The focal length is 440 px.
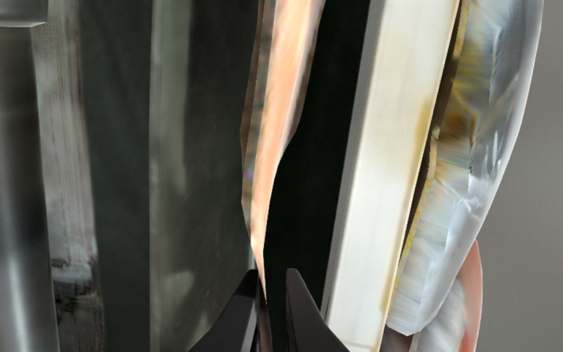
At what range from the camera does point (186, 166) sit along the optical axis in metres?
0.12

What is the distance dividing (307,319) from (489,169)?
0.308ft

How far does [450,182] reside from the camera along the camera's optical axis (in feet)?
0.52

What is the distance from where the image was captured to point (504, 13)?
13.7 cm

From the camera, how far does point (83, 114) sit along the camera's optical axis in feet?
1.05

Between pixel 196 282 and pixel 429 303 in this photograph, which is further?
pixel 429 303

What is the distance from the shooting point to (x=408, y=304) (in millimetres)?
184

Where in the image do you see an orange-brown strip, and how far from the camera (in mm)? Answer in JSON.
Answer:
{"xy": [281, 80], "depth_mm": 95}

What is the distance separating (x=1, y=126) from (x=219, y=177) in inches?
3.02

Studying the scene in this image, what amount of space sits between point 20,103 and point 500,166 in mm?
172

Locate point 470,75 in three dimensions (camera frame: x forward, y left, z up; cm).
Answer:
(14.6, -6.3, 3.3)

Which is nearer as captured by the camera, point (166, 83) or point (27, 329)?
point (166, 83)

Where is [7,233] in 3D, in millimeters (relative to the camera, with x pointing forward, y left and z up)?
(161, 101, -21)

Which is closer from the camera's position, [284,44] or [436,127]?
[284,44]

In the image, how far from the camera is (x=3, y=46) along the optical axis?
0.14 meters

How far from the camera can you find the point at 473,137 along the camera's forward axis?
147 millimetres

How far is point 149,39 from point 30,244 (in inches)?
7.02

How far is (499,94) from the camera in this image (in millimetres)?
144
